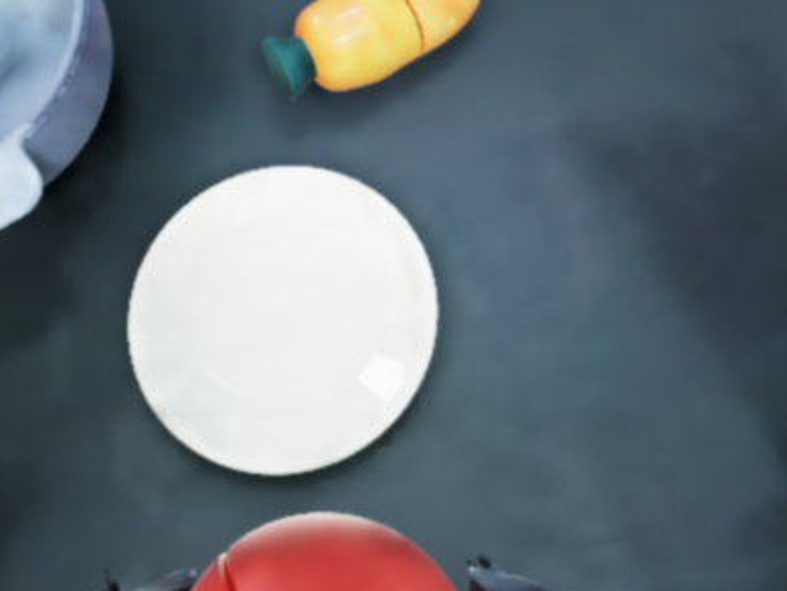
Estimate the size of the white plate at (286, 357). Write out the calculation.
Physical size ≈ 9.8 cm
Opposite edges: (282, 165), (282, 473)
Apparent size = 473 - 165 = 308 px
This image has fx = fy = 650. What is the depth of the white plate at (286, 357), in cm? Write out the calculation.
Depth = focal length × physical size / apparent size = 650 × 9.8 / 308 = 20.7 cm
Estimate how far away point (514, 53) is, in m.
0.250
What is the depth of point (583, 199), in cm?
23.1
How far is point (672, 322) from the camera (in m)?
0.218
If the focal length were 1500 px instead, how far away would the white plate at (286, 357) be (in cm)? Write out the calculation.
Depth = focal length × physical size / apparent size = 1500 × 9.8 / 308 = 47.7 cm
